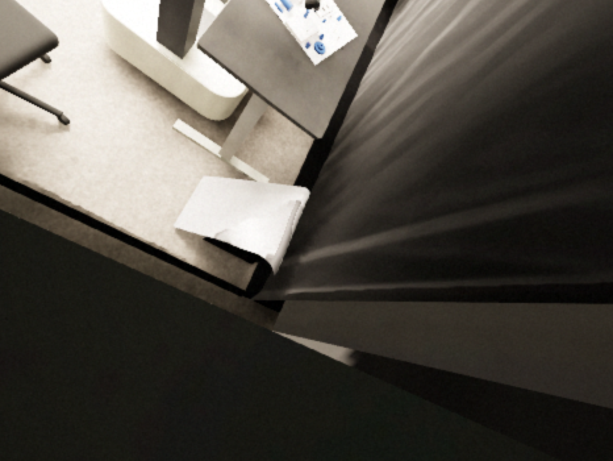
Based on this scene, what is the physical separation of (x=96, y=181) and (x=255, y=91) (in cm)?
97.9

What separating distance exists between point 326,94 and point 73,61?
4.484 feet

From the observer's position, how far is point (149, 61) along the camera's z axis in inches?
64.67

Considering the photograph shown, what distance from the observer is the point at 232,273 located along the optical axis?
5.952ft

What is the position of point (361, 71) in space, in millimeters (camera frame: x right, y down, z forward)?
(471, -1387, 2697)

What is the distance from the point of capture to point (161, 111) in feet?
5.89

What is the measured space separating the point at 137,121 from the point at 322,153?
48.19 inches

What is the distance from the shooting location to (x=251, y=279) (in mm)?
1846

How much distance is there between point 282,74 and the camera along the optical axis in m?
1.31

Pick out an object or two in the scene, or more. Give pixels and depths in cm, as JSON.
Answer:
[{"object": "white curved sheet", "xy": [270, 232], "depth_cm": 146.3}, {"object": "white task board", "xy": [341, 36], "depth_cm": 153.5}]

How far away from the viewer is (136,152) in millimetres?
1684

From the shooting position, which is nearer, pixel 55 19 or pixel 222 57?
pixel 222 57

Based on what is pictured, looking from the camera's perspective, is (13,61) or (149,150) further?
(149,150)

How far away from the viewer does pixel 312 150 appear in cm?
226.4

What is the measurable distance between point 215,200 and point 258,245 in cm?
44.3

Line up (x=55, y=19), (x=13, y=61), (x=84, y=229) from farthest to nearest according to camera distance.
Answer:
1. (x=55, y=19)
2. (x=84, y=229)
3. (x=13, y=61)

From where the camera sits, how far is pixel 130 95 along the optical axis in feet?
5.67

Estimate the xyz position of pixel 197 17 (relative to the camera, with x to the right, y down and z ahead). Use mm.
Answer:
(-518, -1004, 1459)
